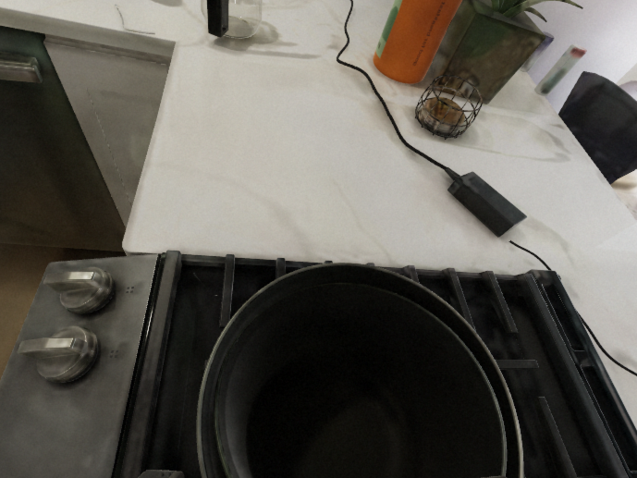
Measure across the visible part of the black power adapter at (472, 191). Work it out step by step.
True span ≈ 15.4 cm
Edge pixels: (446, 168), (514, 228)
Span in the image = √((514 − 446)² + (228 − 168)²) = 91 px
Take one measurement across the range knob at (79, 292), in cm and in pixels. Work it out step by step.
True span ≈ 4.6 cm
Edge pixels: (76, 271), (83, 313)
Span in the image = √((83 − 76)² + (313 − 271)²) = 43 px
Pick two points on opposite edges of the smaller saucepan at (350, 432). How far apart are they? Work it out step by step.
True span ≈ 16.6 cm
Edge pixels: (215, 432), (505, 432)
Span in the image = 505 − 215 = 290 px
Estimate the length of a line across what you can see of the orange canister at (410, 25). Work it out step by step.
True span ≈ 12.5 cm
Edge pixels: (388, 14), (441, 41)
Span in the image = √((441 − 388)² + (41 − 14)²) = 59 px
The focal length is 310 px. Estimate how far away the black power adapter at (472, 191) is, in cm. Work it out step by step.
Depth = focal length × true span ÷ span in the image = 310 × 15.4 ÷ 91 = 52.5 cm
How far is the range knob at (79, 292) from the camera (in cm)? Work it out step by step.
Depth = focal length × true span ÷ span in the image = 310 × 4.6 ÷ 43 = 33.2 cm
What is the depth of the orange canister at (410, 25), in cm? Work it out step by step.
Depth = focal length × true span ÷ span in the image = 310 × 12.5 ÷ 59 = 65.7 cm
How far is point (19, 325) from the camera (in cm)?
114.0
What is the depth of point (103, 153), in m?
0.831
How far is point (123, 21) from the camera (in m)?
0.600
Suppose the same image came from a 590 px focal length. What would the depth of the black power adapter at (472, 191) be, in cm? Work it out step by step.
Depth = focal length × true span ÷ span in the image = 590 × 15.4 ÷ 91 = 99.8 cm
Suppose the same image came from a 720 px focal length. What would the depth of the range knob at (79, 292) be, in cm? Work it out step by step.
Depth = focal length × true span ÷ span in the image = 720 × 4.6 ÷ 43 = 77.0 cm
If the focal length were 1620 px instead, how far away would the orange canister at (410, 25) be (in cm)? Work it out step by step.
Depth = focal length × true span ÷ span in the image = 1620 × 12.5 ÷ 59 = 343.2 cm
